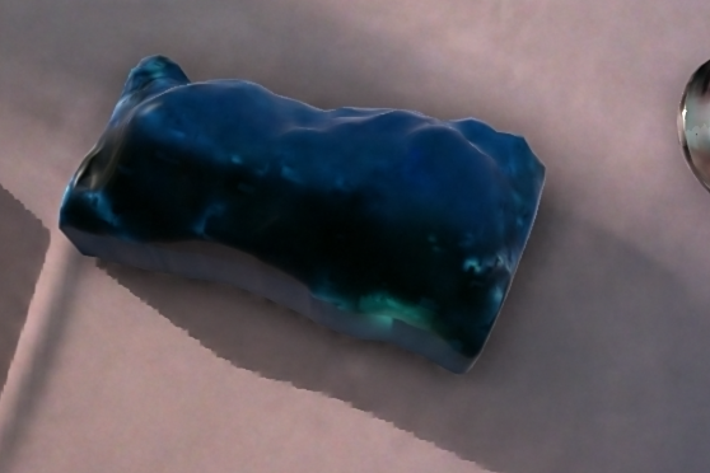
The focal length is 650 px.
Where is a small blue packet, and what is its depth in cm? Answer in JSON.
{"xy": [382, 239], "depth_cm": 13.6}
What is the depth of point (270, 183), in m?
0.139
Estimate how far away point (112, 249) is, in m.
0.162
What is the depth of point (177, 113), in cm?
14.3
